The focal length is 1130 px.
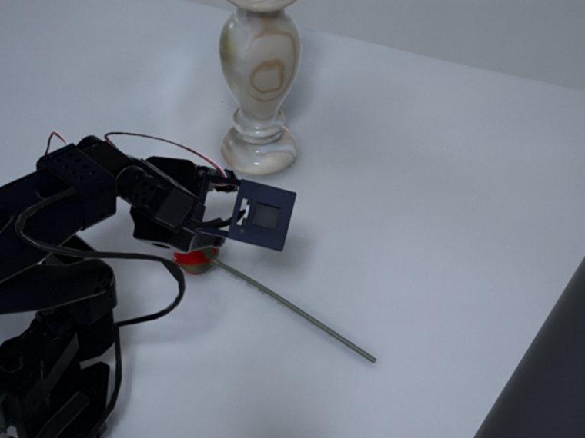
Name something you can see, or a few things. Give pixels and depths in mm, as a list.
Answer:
- marble vase (257, 82): 987 mm
- red rose (205, 259): 965 mm

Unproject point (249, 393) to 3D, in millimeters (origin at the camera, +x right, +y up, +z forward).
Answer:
(-35, -140, 899)

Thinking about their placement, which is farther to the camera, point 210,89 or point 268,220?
point 210,89

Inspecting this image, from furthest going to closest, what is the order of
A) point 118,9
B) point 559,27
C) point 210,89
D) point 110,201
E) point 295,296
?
point 559,27
point 118,9
point 210,89
point 295,296
point 110,201

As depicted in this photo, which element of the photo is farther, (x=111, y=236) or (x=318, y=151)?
(x=318, y=151)

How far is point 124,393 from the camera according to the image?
89.5cm

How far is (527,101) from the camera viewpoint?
1.17 metres

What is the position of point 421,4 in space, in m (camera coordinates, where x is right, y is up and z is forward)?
(0.177, 0.296, 1.548)

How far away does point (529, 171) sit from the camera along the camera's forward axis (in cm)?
109.3

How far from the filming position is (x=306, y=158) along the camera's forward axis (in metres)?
1.09

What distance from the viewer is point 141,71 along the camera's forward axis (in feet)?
3.87

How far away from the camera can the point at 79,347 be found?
0.85m

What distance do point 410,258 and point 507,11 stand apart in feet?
2.00

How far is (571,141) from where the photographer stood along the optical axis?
3.693 ft

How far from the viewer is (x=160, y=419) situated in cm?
87.9

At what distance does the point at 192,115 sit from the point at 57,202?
0.41 metres

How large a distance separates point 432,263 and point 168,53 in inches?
15.34

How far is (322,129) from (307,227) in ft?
0.45
